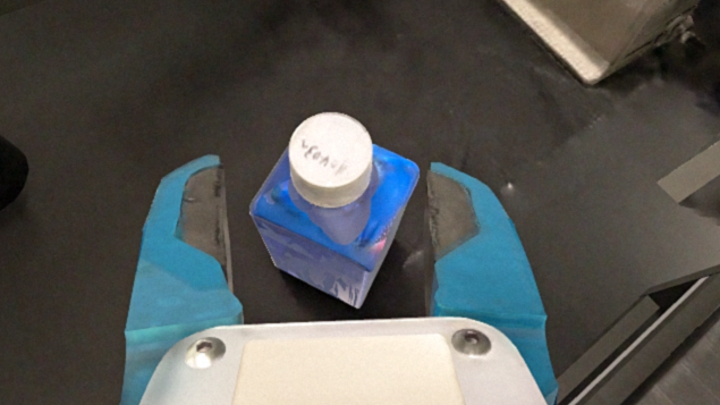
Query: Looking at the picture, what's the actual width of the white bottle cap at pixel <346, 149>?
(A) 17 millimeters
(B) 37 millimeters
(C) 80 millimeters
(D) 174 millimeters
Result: (B)
